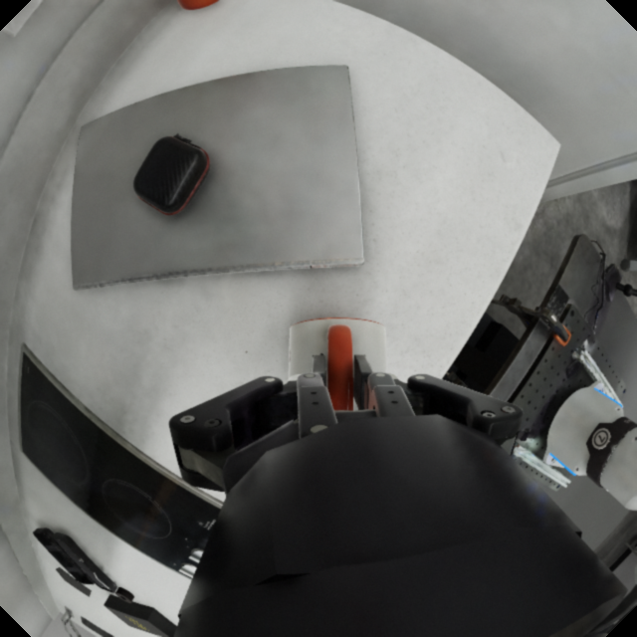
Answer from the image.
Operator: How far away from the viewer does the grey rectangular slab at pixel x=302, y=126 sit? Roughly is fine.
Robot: 25 cm
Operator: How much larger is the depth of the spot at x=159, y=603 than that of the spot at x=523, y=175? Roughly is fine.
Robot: 18 cm
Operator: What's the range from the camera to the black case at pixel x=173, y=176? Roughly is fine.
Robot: 23 cm
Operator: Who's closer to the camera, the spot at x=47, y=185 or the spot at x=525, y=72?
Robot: the spot at x=525, y=72
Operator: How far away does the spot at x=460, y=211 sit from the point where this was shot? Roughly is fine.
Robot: 28 cm
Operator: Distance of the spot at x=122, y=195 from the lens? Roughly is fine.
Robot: 27 cm
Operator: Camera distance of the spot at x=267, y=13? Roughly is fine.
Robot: 24 cm
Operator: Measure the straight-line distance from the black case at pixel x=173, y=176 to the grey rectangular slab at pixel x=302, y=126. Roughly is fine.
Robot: 13 cm
